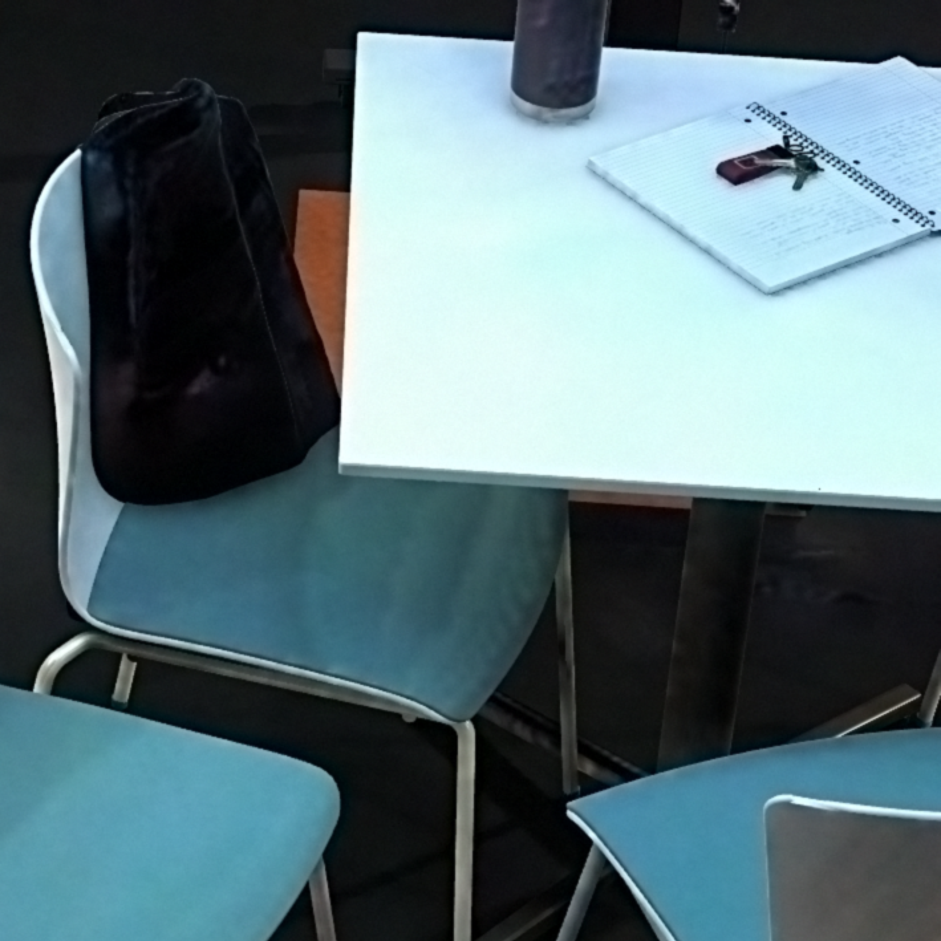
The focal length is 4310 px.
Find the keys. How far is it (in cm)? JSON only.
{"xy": [750, 165], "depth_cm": 411.6}
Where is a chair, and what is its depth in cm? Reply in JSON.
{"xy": [122, 915], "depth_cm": 364.7}
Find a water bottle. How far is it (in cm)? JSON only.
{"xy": [563, 43], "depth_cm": 414.4}
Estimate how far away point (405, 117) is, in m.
4.20
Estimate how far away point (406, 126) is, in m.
4.18
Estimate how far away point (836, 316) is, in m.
3.95
